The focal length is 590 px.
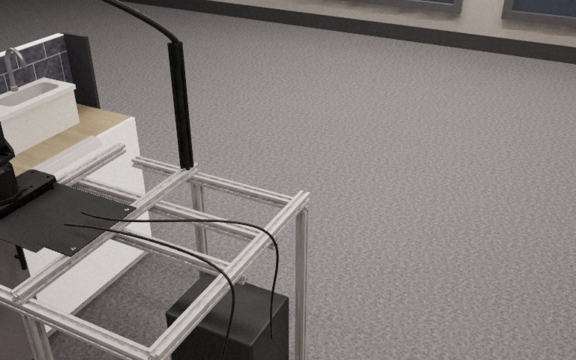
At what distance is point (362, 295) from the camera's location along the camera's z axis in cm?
176.3

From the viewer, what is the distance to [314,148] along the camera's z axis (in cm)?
260.6

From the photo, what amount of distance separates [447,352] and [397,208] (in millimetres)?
705

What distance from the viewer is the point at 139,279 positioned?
72.04 inches

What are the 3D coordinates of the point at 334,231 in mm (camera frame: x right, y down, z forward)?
(160, 179, 2053)

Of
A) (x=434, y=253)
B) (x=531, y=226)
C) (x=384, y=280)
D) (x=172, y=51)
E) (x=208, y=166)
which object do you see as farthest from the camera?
(x=208, y=166)

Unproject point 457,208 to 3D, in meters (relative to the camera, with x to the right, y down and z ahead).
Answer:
(0.624, 0.107, 2.177)

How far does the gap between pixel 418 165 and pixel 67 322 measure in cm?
185.2

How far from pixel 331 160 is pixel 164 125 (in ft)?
2.78

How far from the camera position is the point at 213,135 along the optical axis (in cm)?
271.9

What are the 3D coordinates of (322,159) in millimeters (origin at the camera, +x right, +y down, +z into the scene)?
(145, -88, 2514)

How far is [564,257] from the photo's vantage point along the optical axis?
75.71 inches

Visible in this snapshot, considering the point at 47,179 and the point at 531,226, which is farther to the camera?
the point at 531,226

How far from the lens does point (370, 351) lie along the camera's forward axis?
5.157 ft

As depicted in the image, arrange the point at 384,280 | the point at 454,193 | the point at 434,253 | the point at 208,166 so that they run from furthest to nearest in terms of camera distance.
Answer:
the point at 208,166
the point at 454,193
the point at 434,253
the point at 384,280

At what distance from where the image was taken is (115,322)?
1.67 m

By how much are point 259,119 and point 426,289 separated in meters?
1.37

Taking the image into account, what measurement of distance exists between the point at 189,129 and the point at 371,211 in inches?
44.79

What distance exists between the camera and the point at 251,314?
1.19 metres

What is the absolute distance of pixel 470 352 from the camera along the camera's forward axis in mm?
1569

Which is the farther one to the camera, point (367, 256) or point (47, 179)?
point (367, 256)

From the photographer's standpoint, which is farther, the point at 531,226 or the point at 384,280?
the point at 531,226

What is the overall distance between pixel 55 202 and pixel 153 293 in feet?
2.47
